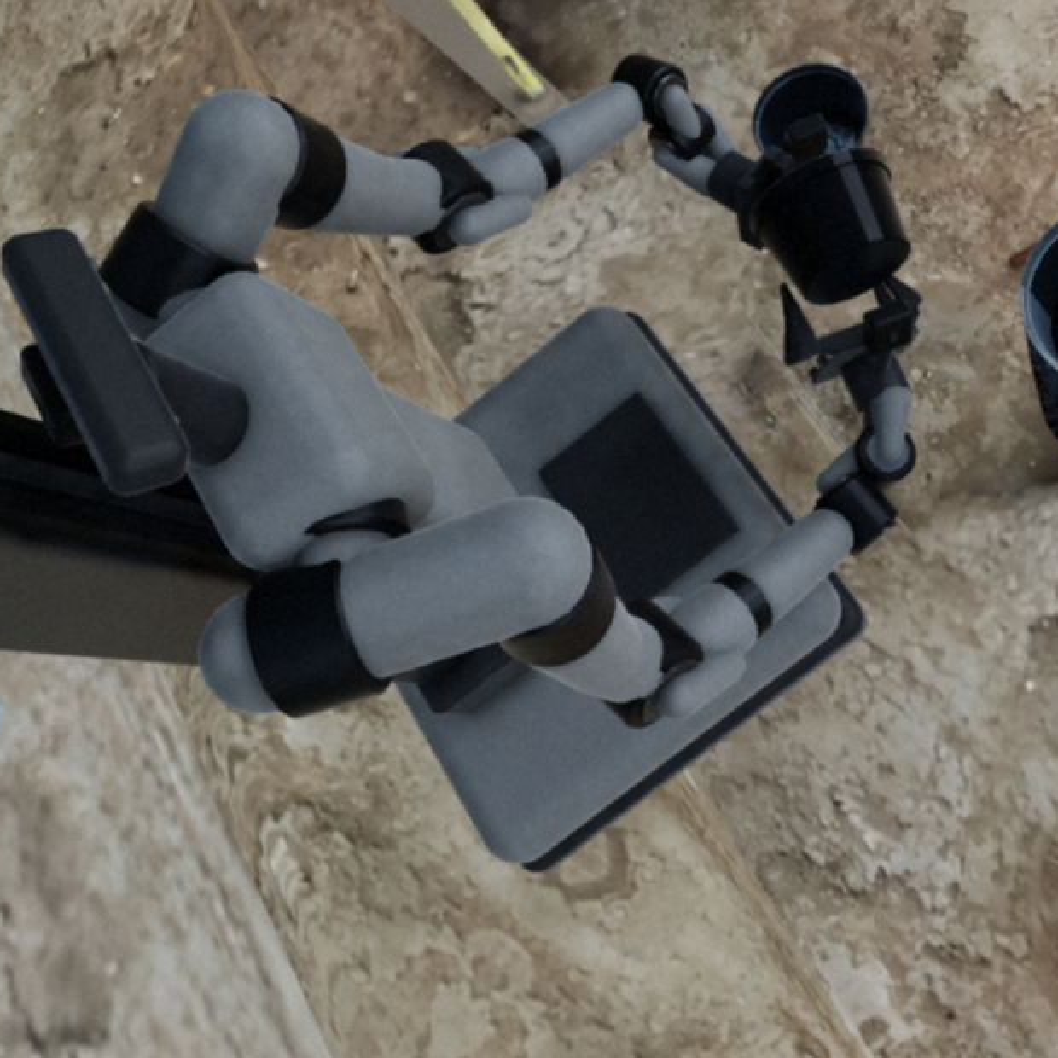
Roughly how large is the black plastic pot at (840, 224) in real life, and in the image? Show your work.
Actual size ≈ 12.4 cm
Edge pixels: (775, 257), (894, 198)
Size in pixels = sqrt((894 - 775)^2 + (257 - 198)^2) = 133 px
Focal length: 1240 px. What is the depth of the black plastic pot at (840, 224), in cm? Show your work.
Depth = focal length * actual size / size in pixels = 1240 * 12.4 / 133 = 115.6 cm
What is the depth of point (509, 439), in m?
1.44
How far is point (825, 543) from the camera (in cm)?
112.5
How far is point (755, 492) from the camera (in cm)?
135.6
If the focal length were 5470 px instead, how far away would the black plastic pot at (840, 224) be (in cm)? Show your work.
Depth = focal length * actual size / size in pixels = 5470 * 12.4 / 133 = 510.0 cm
